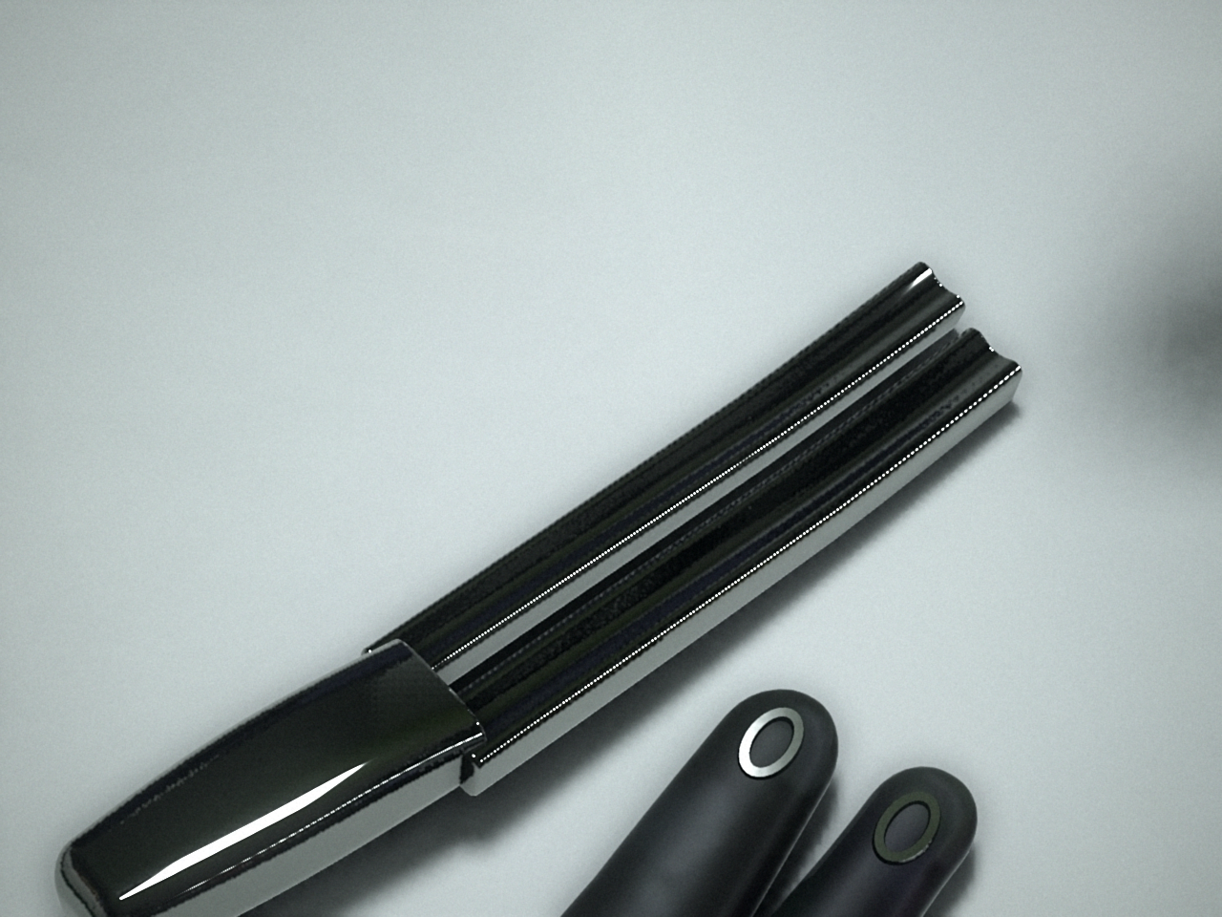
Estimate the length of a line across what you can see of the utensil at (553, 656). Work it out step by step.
Physical size ≈ 3.3 cm
Endpoints: (490, 563), (591, 713)
Size in the image = sqrt((591 - 490)^2 + (713 - 563)^2) = 181 px
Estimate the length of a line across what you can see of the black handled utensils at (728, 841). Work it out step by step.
Physical size ≈ 2.4 cm
Endpoints: (664, 788), (774, 878)
Size in the image = sqrt((774 - 664)^2 + (878 - 788)^2) = 142 px
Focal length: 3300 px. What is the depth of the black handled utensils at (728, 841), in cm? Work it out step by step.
Distance from the camera = focal length * physical size / size in the image = 3300 * 2.4 / 142 = 55.8 cm
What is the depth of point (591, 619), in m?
0.57
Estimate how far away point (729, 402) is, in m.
0.61
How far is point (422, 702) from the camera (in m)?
0.56
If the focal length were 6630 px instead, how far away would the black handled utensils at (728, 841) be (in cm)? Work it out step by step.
Distance from the camera = focal length * physical size / size in the image = 6630 * 2.4 / 142 = 112.1 cm
